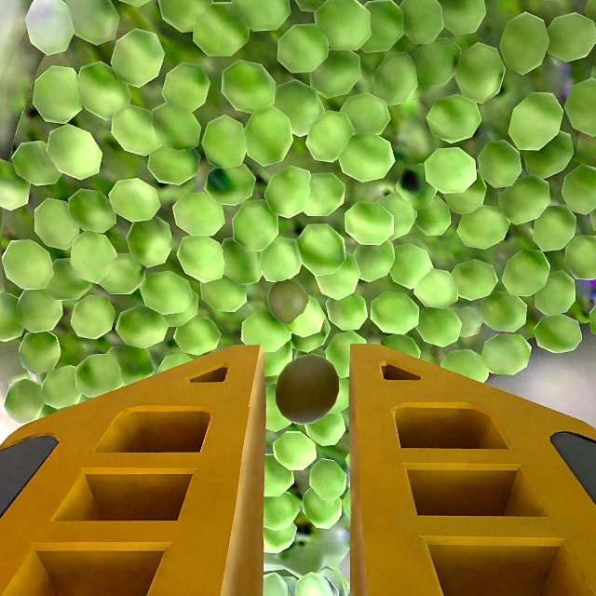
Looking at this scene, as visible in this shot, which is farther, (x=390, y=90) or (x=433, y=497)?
(x=390, y=90)

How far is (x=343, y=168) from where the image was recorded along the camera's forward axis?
0.447ft

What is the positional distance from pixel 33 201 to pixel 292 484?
0.312ft

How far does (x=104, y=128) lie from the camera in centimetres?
14.2

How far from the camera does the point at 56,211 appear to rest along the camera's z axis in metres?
0.136

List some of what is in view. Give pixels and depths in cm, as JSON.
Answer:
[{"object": "shelled pea", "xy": [310, 398], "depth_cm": 9.2}]

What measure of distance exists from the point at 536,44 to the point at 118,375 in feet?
0.368

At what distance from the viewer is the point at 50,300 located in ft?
0.460

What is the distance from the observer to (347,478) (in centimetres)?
16.7

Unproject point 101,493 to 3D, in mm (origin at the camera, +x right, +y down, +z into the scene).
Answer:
(-19, 19, 63)

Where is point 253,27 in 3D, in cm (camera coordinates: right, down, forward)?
(-0.9, -5.4, 12.8)

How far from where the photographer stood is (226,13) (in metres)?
0.127

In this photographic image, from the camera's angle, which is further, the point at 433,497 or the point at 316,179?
the point at 316,179

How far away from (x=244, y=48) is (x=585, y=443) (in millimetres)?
107

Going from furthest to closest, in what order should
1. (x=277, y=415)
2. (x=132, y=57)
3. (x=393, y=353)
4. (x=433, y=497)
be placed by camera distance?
(x=277, y=415), (x=132, y=57), (x=393, y=353), (x=433, y=497)

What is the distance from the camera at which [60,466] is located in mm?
62

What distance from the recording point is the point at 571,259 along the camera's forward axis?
5.75 inches
